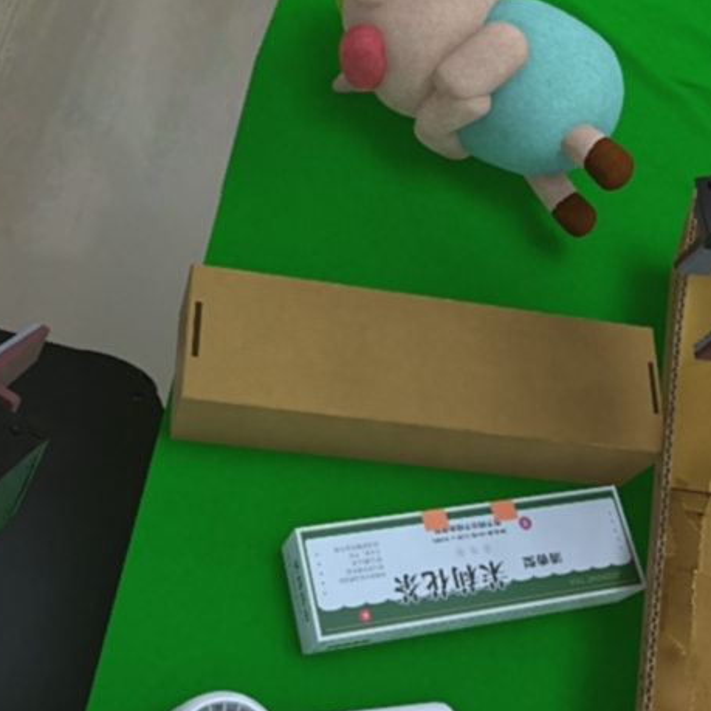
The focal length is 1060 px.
the surface at <581, 539> range from camera: 22.6 inches
est. distance the surface at <581, 539> to the long narrow cardboard box at pixel <451, 380>: 4.4 inches
depth to the surface at <380, 454>: 23.2 inches
estimated 3D distance, the surface at <194, 429> to the surface at <453, 19>: 11.2 inches
the surface at <67, 417> observed depth: 39.6 inches
the long narrow cardboard box at pixel <451, 380> depth estimate: 22.4 inches
the surface at <541, 129> z-depth: 25.2 inches
3D dist the surface at <67, 417> to the surface at <541, 129>: 22.2 inches
